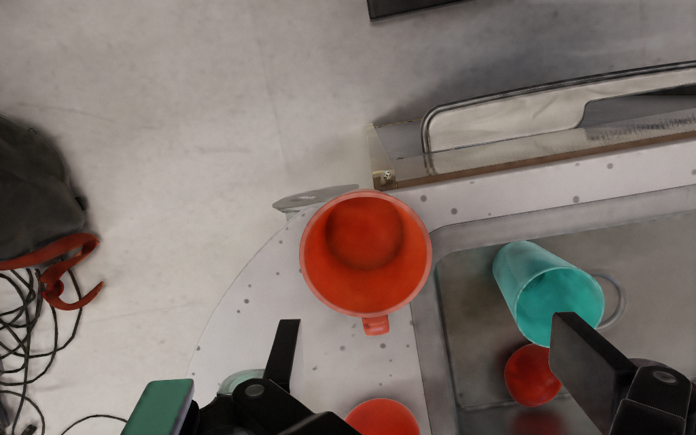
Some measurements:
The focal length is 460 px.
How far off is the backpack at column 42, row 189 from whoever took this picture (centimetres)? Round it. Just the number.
68
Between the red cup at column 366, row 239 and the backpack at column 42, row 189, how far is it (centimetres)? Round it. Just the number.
63
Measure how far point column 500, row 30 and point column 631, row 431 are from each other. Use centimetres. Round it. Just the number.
76
